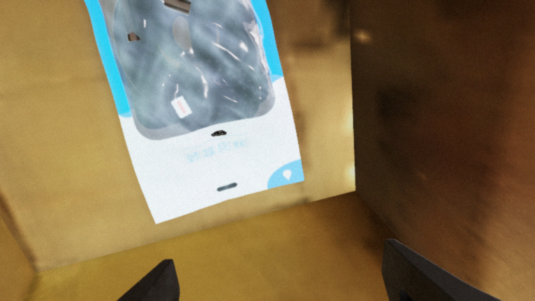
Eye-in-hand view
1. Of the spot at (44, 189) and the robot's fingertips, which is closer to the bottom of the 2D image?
The robot's fingertips.
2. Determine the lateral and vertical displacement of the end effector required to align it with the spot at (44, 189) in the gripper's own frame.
Left by 22.8 cm; down by 11.2 cm.
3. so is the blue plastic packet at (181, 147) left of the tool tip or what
Yes.
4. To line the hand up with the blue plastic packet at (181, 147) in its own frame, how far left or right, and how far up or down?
Left by 8.0 cm; down by 6.1 cm.
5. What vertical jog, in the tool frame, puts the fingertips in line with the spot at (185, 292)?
Down by 20.1 cm.
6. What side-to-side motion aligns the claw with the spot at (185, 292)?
Left by 8.2 cm.
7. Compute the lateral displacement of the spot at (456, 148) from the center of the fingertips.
Right by 14.8 cm.
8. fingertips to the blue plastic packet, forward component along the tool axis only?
21.8 cm.
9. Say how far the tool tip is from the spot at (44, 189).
34.2 cm.
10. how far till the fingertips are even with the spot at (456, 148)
15.8 cm.
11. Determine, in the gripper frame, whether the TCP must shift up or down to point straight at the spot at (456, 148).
Down.
